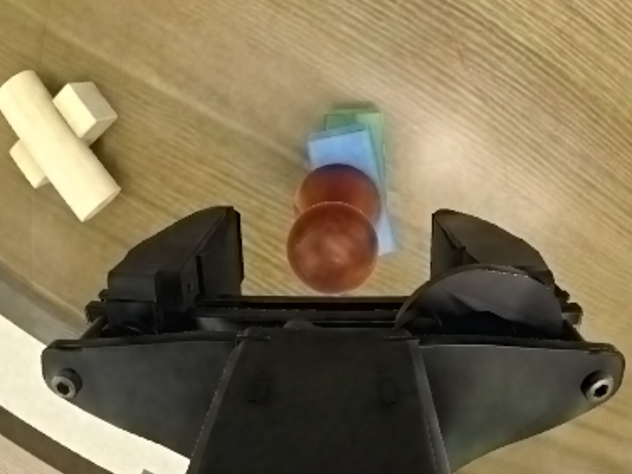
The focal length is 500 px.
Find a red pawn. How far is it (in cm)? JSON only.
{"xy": [340, 199], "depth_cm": 19.5}
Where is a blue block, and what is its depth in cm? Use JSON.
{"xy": [338, 145], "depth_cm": 22.1}
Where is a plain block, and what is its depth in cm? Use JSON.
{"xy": [93, 111], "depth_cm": 24.9}
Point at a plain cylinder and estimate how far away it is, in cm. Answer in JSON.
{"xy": [21, 103], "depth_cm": 23.1}
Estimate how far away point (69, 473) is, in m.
0.184
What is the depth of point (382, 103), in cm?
27.4
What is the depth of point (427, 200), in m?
0.288
